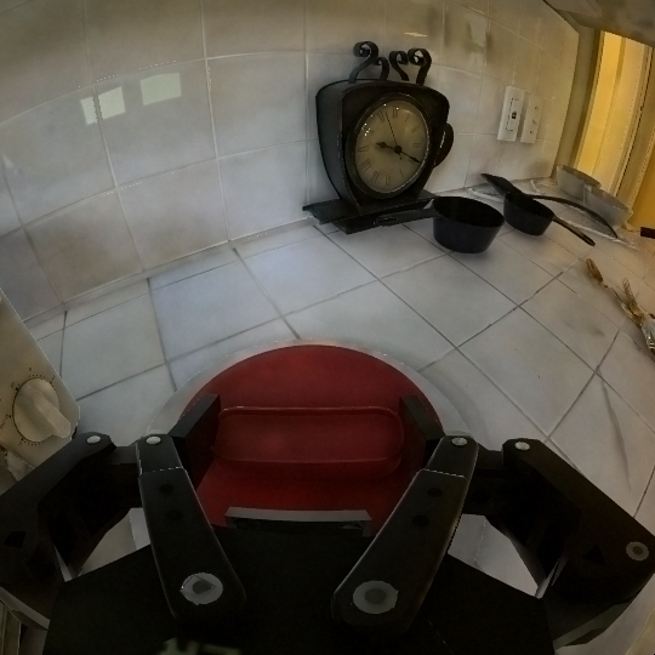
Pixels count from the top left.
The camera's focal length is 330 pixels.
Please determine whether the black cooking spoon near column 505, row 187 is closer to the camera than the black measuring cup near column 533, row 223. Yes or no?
no
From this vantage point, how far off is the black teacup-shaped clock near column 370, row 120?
12.0 in from the camera.
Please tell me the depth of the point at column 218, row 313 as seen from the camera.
Looks like 11.6 in.
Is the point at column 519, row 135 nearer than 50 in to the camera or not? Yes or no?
yes
